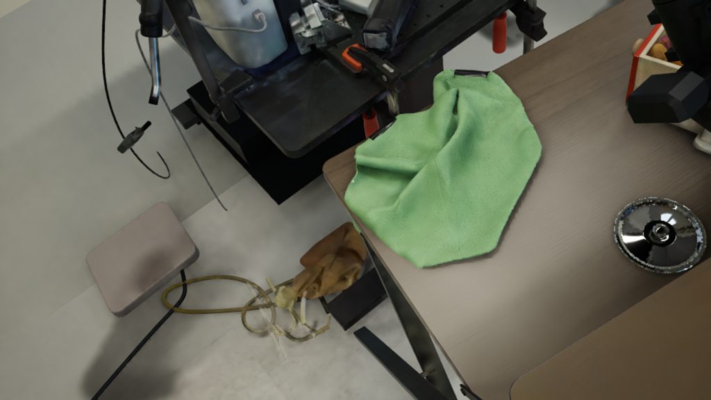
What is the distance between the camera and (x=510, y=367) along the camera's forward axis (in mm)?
715

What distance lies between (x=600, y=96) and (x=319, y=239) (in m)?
0.90

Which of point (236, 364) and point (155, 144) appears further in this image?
point (155, 144)

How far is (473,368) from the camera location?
2.361ft

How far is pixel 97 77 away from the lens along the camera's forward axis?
2071mm

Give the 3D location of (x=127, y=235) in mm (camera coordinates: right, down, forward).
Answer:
(-572, 90, 1702)

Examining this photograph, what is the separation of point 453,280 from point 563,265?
12.5 cm

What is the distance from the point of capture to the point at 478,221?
0.81 m

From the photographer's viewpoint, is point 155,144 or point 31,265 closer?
point 31,265

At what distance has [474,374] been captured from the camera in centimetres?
71.6

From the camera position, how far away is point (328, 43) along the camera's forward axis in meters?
0.95

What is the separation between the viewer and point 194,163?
1.84m

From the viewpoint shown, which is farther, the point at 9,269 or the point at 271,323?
the point at 9,269

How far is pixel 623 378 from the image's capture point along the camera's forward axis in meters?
0.57

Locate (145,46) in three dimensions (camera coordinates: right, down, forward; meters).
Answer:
(-0.654, -0.477, 2.116)

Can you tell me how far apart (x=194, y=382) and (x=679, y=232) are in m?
1.09

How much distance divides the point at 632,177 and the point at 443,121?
0.782ft
